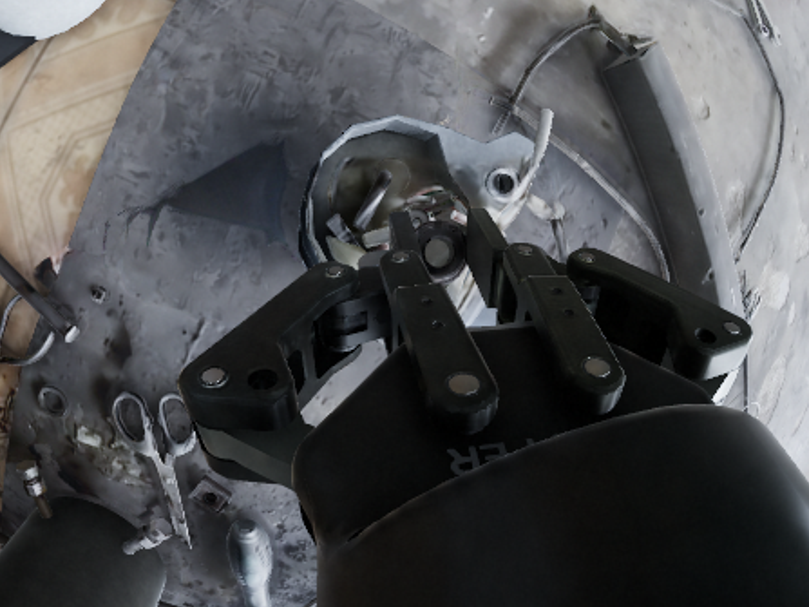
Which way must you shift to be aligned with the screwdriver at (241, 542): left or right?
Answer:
left
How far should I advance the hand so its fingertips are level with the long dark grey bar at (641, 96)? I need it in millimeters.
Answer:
~156mm
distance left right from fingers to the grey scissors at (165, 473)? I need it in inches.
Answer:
left 6.9in
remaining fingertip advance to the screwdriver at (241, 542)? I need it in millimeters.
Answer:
~9mm
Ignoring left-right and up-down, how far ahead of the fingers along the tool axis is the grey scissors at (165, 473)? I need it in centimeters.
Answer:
~4.4cm
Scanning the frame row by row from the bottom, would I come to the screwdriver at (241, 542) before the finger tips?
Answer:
yes
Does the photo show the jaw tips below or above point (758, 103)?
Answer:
below
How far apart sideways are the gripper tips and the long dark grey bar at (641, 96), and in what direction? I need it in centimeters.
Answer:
right 19.1cm
